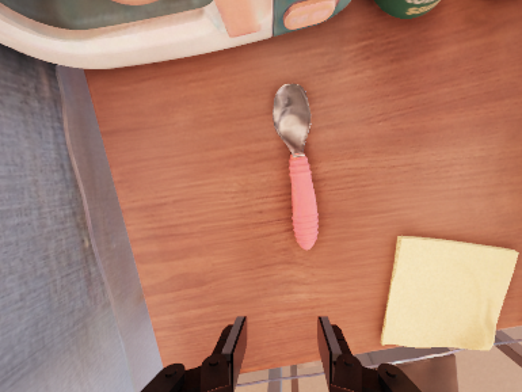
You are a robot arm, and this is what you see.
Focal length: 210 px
the spoon at (294,103) horizontal side vs hand = Right.
the surface at (137,50) horizontal side vs hand = Left.
the yellow folded cloth at (463,311) horizontal side vs hand = Right.
the surface at (170,276) horizontal side vs hand = Left.
the surface at (450,179) horizontal side vs hand = Right.
